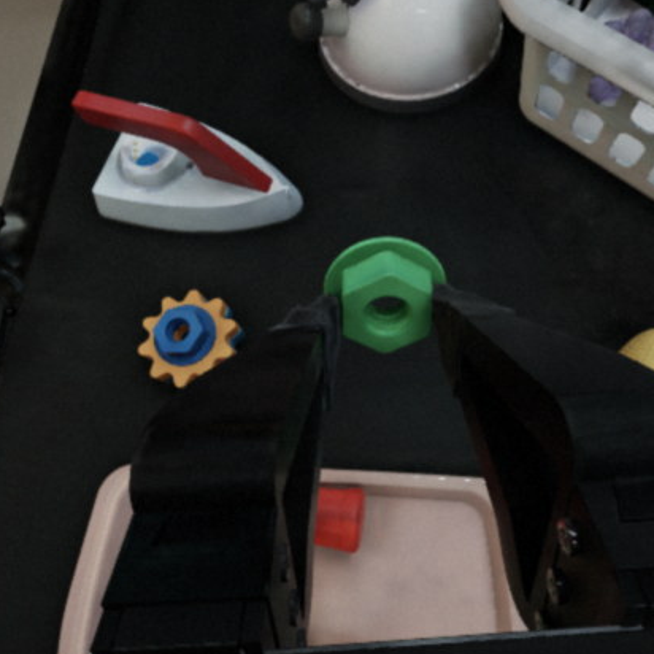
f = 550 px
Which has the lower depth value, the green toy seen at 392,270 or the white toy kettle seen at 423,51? the green toy
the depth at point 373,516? 28.7 cm
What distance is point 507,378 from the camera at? 9.6 cm
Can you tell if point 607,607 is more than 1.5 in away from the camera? yes
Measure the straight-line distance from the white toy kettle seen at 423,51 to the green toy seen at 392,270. 22.9 cm
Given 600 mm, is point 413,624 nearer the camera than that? yes
